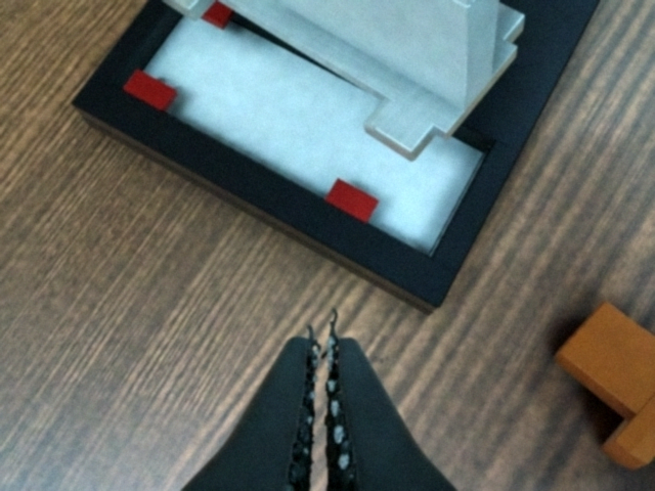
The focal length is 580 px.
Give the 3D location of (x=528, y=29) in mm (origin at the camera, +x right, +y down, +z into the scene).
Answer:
(82, -88, 236)

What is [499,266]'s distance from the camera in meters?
0.233

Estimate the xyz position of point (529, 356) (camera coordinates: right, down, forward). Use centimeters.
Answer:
(7.8, 4.3, 22.4)

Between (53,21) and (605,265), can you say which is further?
(53,21)

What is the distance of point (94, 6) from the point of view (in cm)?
25.7

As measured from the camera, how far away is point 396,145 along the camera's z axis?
15.8 centimetres

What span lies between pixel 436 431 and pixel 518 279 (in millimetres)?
67

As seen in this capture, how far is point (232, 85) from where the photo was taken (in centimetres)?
24.0

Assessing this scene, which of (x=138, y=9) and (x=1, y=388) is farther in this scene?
(x=138, y=9)

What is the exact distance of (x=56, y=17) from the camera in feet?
0.837

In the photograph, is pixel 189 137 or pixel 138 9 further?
pixel 138 9

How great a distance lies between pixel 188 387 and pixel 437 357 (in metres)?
0.095

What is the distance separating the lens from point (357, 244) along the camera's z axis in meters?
0.212

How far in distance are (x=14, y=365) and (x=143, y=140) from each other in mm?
97

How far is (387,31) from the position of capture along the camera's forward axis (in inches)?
5.88

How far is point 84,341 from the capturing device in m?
0.221

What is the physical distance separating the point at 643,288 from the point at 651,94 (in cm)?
8.7
